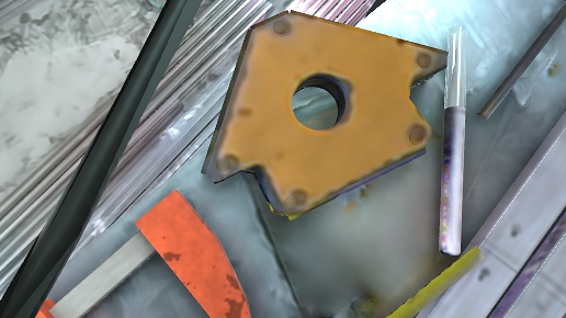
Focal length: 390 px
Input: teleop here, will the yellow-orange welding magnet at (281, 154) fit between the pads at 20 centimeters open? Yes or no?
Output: yes
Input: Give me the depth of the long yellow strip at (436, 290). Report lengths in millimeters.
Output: 210
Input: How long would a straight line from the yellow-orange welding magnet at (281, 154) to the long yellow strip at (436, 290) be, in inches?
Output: 4.3
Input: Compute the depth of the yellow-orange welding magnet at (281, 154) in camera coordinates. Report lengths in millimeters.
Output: 206
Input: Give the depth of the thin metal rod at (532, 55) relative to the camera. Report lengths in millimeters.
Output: 221
